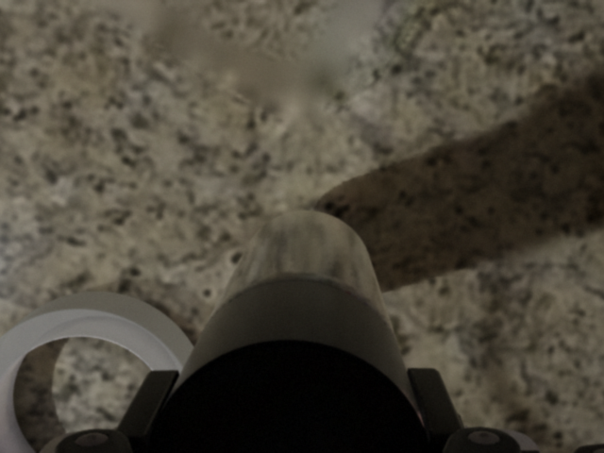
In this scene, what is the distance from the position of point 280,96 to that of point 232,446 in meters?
0.222

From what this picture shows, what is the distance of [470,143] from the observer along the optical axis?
34.3cm

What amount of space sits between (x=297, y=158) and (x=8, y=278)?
13.7 cm

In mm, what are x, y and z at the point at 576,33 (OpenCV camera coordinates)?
(116, -82, 336)

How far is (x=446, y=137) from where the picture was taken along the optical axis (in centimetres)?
34.2

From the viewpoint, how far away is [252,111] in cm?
34.1

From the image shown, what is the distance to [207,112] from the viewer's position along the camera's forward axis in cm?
34.1

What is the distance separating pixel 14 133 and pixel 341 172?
141 mm

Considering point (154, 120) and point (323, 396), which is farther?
point (154, 120)

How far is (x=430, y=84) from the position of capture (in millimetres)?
339

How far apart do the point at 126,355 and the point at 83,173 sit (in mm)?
83

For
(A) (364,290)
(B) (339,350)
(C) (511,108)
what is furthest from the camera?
(C) (511,108)

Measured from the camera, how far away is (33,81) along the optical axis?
0.339 m

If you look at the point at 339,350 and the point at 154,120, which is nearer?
the point at 339,350

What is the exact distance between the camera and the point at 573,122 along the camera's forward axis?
1.121 feet

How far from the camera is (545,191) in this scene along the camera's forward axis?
34.6 cm

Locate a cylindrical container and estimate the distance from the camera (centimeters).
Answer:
[267, 253], 22.6 centimeters

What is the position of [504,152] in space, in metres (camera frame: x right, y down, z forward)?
(0.088, -0.032, 0.343)
